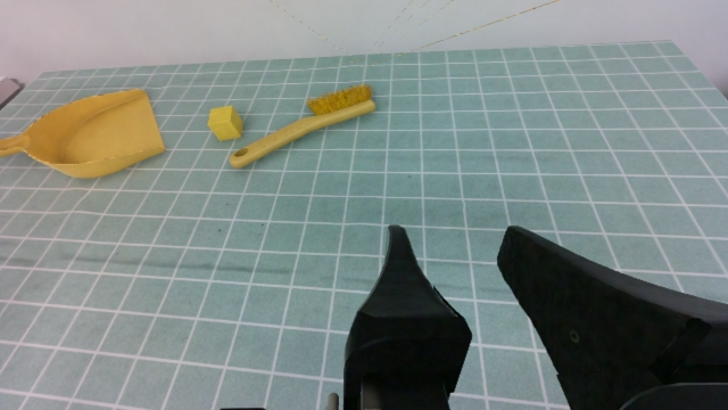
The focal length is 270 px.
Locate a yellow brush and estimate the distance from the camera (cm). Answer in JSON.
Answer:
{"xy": [347, 107], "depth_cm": 40.3}

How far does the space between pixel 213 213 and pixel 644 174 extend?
53.4 centimetres

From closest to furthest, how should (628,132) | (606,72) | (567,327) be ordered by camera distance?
(567,327)
(628,132)
(606,72)

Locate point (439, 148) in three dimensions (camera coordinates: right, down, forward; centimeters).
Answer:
(10.4, -7.8, 36.9)

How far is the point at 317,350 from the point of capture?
10.05 inches

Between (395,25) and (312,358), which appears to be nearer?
(312,358)

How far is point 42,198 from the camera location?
0.39 m

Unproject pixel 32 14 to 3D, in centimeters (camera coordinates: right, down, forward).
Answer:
(-59.3, -34.1, 47.8)

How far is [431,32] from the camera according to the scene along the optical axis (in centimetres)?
45.9

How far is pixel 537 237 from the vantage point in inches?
4.22

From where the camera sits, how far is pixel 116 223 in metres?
0.35

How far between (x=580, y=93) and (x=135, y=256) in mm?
647

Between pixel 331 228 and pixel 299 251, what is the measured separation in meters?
0.04

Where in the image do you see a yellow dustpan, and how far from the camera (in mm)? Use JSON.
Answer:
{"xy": [75, 149], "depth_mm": 432}

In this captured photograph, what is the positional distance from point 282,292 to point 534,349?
24.7 cm

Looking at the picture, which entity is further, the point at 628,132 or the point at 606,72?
the point at 606,72

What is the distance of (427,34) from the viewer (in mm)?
463

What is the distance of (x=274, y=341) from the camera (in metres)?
0.26

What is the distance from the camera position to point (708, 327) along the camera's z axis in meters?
0.05
